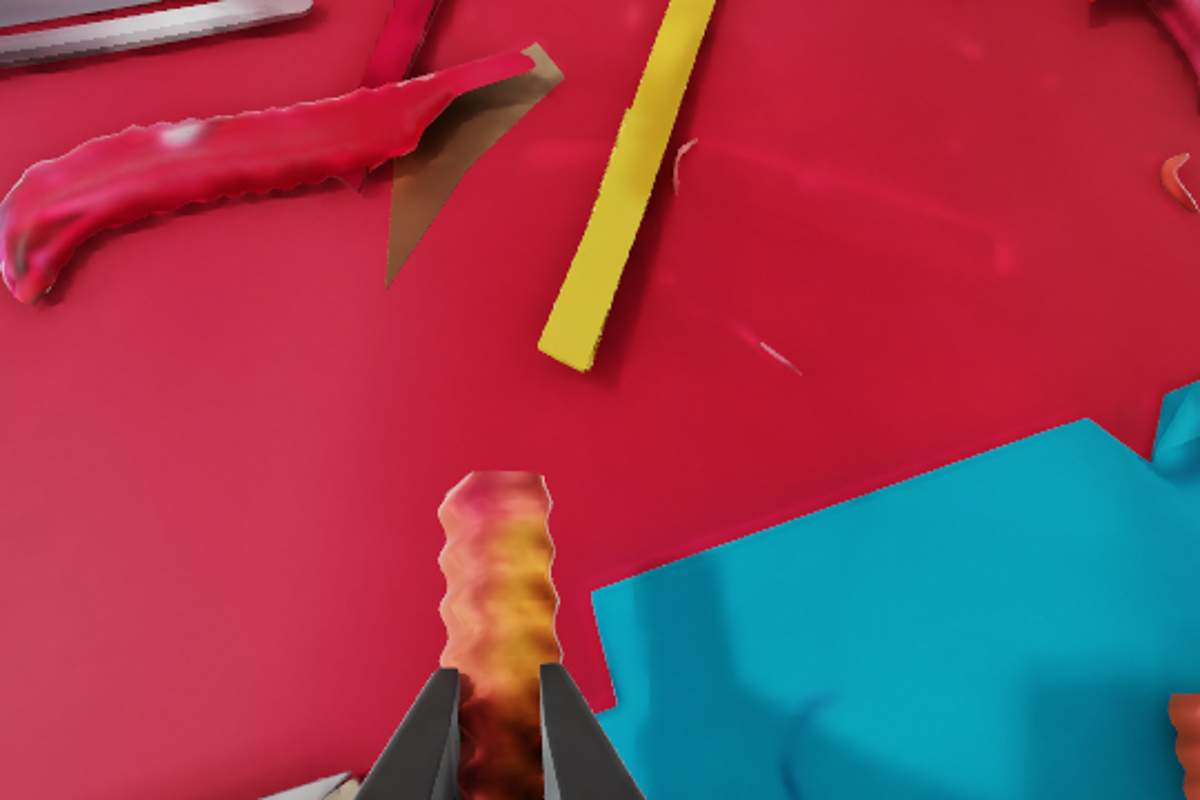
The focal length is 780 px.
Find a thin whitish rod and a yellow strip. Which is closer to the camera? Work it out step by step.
Thin whitish rod: at (76, 41), depth ≈ 21.8 cm
Yellow strip: at (603, 241), depth ≈ 19.5 cm
Compare the depths: 19.5 < 21.8
Closer to the camera: yellow strip
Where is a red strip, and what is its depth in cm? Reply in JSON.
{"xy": [414, 18], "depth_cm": 22.8}
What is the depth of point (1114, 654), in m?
0.170
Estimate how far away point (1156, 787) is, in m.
0.159
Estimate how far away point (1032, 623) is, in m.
0.171
